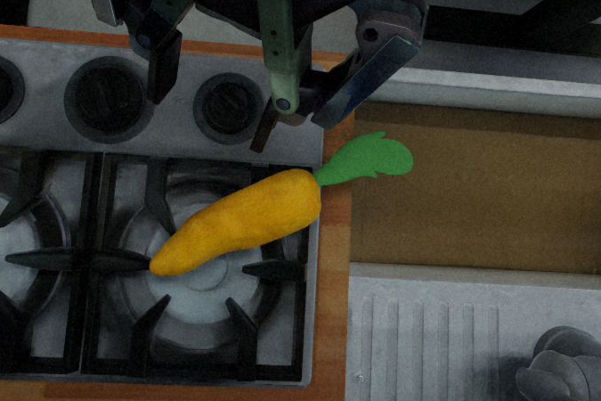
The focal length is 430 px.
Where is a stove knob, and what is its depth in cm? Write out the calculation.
Location: (234, 110)
Edges: (202, 107), (257, 107)
Size in pixels = 257 − 202 = 55 px
True size ≈ 3.7 cm
Distance from the camera = focal length × true size / size in pixels = 430 × 3.7 / 55 = 28.9 cm
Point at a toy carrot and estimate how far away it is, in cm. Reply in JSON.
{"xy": [227, 232], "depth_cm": 24.0}
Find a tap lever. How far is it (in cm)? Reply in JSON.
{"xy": [556, 378], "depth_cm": 24.8}
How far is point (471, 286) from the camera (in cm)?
31.0
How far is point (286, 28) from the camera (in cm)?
16.0
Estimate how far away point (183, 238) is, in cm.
24.4
